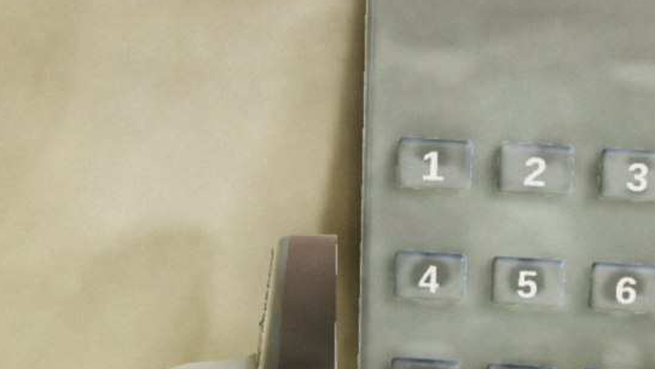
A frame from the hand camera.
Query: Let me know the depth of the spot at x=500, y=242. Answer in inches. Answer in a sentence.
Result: The spot at x=500, y=242 has a depth from the camera of 6.9in.
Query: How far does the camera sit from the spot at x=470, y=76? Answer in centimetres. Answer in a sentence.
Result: Measured from the camera, the spot at x=470, y=76 is 16.8cm away.
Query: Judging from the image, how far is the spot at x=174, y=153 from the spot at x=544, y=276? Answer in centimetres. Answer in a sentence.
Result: As the crow flies, the spot at x=174, y=153 to the spot at x=544, y=276 is 5.1cm.
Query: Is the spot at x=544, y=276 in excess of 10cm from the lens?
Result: yes
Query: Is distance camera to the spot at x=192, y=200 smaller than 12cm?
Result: no
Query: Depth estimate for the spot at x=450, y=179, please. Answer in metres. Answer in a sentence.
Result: In this image, the depth of the spot at x=450, y=179 is roughly 0.172m.
